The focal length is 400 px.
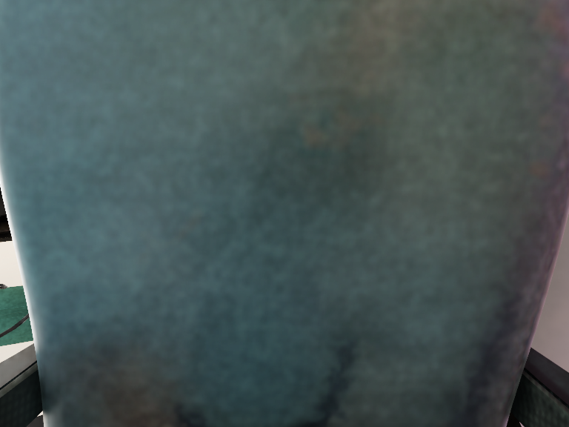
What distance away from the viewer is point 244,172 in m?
0.062

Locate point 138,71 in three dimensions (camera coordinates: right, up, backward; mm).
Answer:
(-22, 22, -60)

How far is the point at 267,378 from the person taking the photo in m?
0.065

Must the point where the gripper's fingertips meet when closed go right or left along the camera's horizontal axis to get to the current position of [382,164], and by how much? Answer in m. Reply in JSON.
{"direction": "right", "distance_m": 0.016}

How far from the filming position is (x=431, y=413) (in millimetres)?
65

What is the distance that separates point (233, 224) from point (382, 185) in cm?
2.4

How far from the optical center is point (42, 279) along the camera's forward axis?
0.064m

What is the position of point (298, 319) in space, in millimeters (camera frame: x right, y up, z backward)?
(2, -17, -64)

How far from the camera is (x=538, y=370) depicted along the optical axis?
70 mm

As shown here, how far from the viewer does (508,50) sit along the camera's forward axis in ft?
0.193

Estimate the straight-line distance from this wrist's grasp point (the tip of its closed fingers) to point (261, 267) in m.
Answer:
0.040

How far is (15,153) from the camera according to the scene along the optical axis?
0.203ft

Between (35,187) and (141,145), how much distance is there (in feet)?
0.060

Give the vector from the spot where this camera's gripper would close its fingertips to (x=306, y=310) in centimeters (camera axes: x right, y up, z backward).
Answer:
(0.5, 1.3, 3.4)

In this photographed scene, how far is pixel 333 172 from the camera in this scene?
6.1 centimetres

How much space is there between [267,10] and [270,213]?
0.100 feet

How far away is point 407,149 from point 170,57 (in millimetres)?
39

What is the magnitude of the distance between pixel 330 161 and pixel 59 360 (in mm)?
55

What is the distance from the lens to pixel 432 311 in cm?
6.3

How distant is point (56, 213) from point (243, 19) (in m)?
0.042

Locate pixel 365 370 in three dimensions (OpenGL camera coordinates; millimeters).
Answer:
(13, -25, -65)
